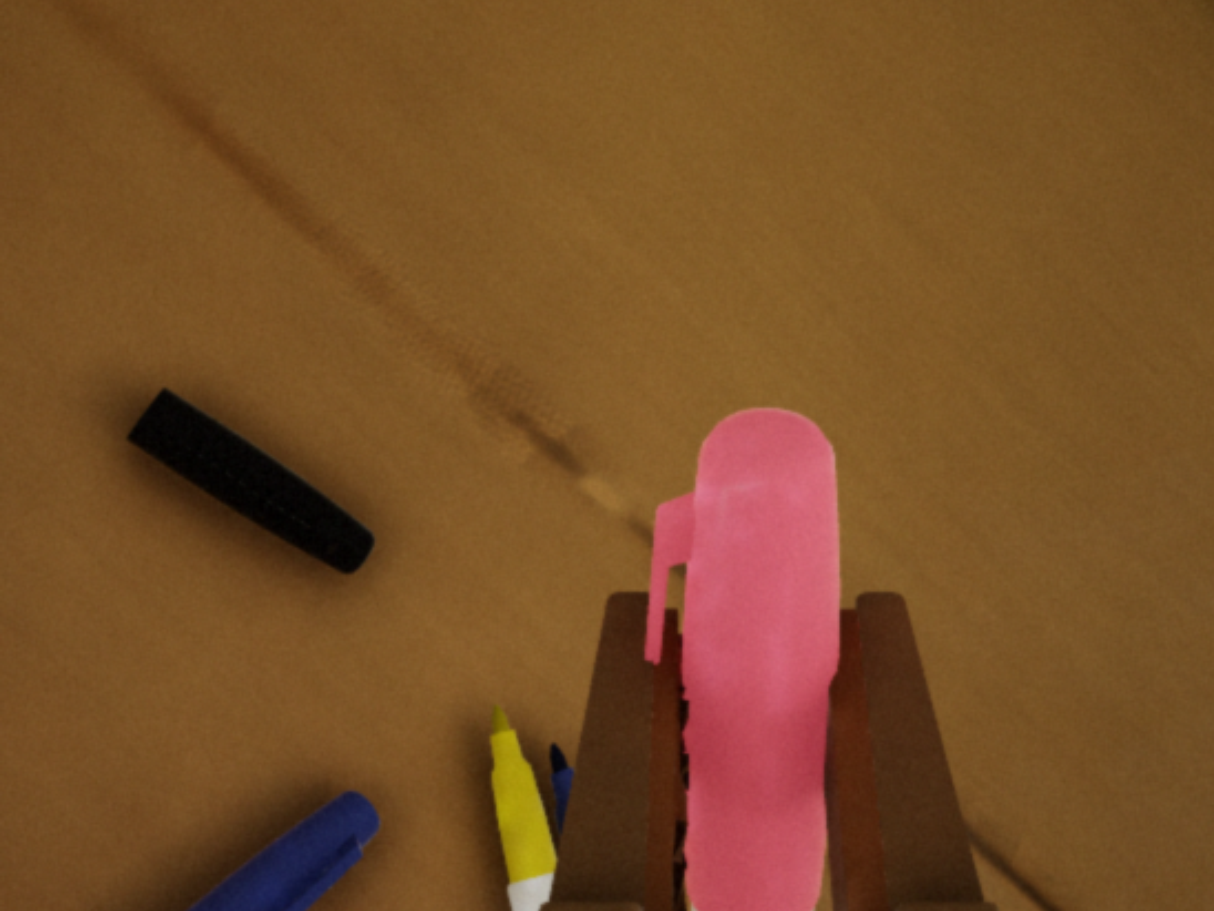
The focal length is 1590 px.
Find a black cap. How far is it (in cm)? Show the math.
Position in the image: (255, 479)
Endpoints: (144, 412), (365, 559)
Span in pixels = sqrt((365 - 144)^2 + (559 - 412)^2) = 265 px
Actual span ≈ 5.3 cm
Distance from the camera = focal length * actual span / span in pixels = 1590 * 5.3 / 265 = 31.8 cm
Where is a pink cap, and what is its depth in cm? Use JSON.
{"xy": [743, 617], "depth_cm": 12.6}
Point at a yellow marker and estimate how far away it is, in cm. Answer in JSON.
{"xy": [537, 861], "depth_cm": 32.4}
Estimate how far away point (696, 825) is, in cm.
14.3
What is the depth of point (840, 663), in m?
0.14
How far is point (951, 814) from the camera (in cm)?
12.2
